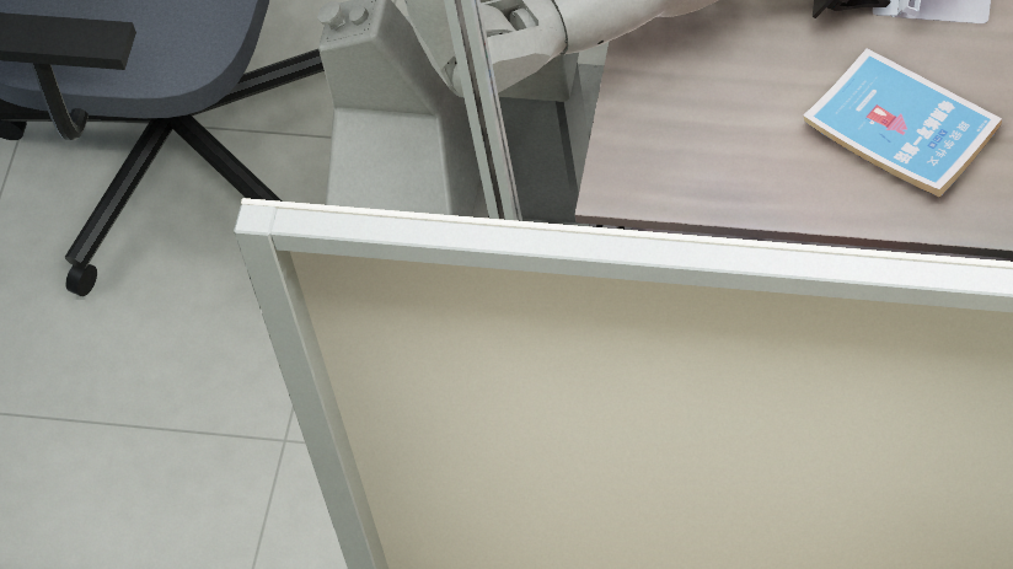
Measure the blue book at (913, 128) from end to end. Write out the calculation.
True size ≈ 22.9 cm
Opposite edges: (832, 86), (973, 160)
Apparent size = √((973 - 832)² + (160 - 86)²) = 159 px
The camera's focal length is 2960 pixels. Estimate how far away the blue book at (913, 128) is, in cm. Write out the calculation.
Depth = focal length · true size / apparent size = 2960 · 22.9 / 159 = 426.3 cm
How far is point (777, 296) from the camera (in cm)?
279.0
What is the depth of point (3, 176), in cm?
509.8
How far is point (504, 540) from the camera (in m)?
3.290
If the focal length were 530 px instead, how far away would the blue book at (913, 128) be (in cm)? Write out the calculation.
Depth = focal length · true size / apparent size = 530 · 22.9 / 159 = 76.3 cm
